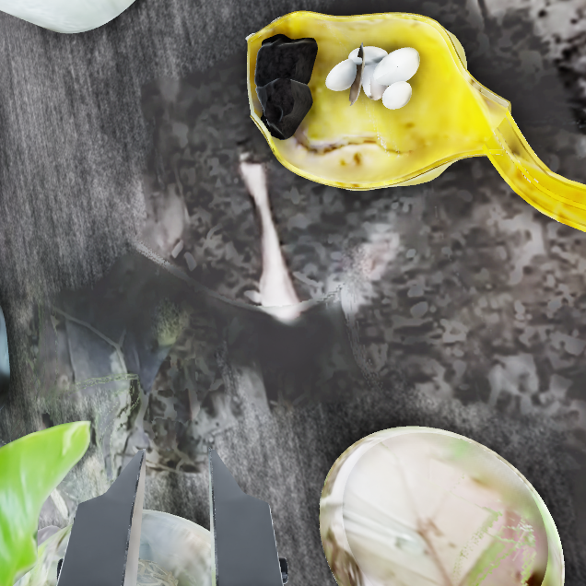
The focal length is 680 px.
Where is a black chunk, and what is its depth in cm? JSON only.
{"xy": [279, 49], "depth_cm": 36.6}
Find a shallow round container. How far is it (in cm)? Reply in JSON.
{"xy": [464, 555], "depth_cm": 33.4}
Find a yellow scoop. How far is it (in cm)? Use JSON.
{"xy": [441, 102], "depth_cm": 33.3}
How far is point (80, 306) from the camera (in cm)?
48.6
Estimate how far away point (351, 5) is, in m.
0.365
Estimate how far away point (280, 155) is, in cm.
36.3
